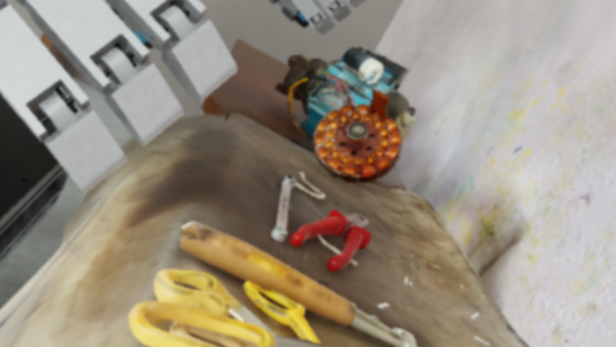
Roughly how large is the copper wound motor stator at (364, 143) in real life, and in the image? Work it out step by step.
Actual size ≈ 12.9 cm
Edges: (313, 143), (401, 143)
Size in pixels = 401 − 313 = 88 px
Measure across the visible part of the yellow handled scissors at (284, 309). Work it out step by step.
Actual size ≈ 6.6 cm
Edges: (245, 282), (312, 329)
Size in pixels = √((312 − 245)² + (329 − 282)²) = 82 px
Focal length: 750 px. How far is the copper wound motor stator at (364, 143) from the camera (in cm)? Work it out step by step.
Distance from the camera = focal length × actual size / size in pixels = 750 × 12.9 / 88 = 109.9 cm
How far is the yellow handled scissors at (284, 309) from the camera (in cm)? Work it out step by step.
Distance from the camera = focal length × actual size / size in pixels = 750 × 6.6 / 82 = 60.4 cm
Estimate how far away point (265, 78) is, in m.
1.608
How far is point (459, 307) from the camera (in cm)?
84.0
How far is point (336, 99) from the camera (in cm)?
126.6
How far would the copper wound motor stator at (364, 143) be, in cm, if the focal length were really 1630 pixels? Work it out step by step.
Distance from the camera = focal length × actual size / size in pixels = 1630 × 12.9 / 88 = 238.9 cm
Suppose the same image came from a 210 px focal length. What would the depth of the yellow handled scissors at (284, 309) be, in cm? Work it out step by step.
Distance from the camera = focal length × actual size / size in pixels = 210 × 6.6 / 82 = 16.9 cm
